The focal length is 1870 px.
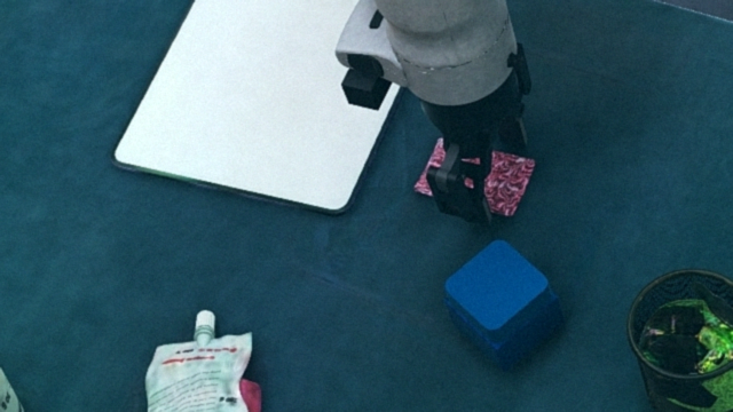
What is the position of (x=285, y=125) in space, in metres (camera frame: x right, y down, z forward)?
(-0.069, -0.069, 1.587)

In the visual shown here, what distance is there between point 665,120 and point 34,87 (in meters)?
0.569

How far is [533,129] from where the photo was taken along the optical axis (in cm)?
153.3

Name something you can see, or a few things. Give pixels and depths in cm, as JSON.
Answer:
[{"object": "mesh container", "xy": [659, 403], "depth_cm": 134.0}, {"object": "blue block", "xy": [488, 283], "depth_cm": 139.3}]

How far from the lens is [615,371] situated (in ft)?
4.579

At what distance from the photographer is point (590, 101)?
1.536m

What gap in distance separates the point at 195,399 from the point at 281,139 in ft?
0.861

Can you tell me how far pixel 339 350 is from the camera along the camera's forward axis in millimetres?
1460

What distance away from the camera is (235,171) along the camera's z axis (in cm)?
157.3

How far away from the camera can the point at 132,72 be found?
1666mm

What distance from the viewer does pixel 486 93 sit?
134.5 centimetres

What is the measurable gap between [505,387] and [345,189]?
23.2 cm

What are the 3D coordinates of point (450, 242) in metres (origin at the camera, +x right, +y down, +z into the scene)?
(0.067, 0.029, 1.492)

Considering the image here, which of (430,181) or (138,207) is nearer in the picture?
(430,181)

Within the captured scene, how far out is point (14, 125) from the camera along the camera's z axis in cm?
166.4

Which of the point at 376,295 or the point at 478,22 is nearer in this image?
the point at 478,22

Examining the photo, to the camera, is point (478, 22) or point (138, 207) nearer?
point (478, 22)

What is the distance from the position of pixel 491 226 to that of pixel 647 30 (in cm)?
22.3
